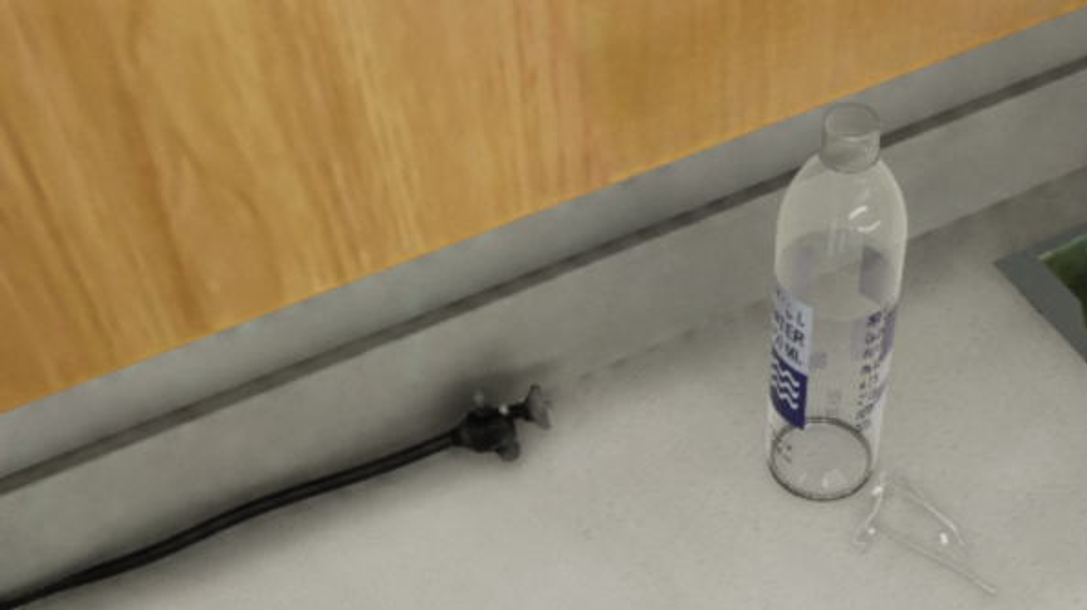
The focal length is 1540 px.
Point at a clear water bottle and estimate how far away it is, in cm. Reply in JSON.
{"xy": [855, 301], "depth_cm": 85.8}
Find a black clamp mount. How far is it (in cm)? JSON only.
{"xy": [488, 424], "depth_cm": 100.8}
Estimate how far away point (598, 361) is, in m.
1.079
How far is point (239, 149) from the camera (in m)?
0.393
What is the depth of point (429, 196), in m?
0.437
